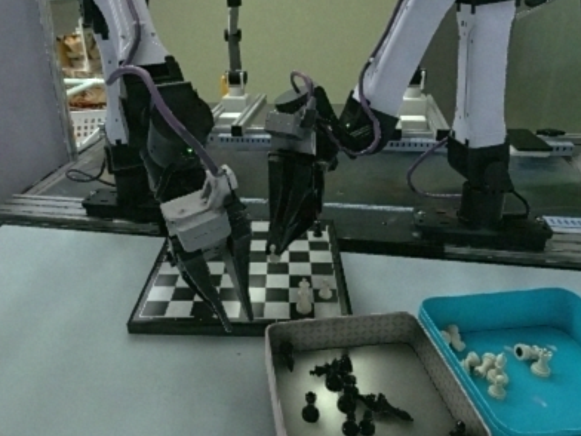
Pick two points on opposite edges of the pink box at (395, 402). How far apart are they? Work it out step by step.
Physical size ~ 18.3 cm
Edges: (274, 416), (468, 395)
Apparent size = sqrt((468 - 274)**2 + (416 - 395)**2) = 195 px
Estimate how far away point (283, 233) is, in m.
0.590
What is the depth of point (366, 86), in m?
0.653
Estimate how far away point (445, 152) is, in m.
1.145
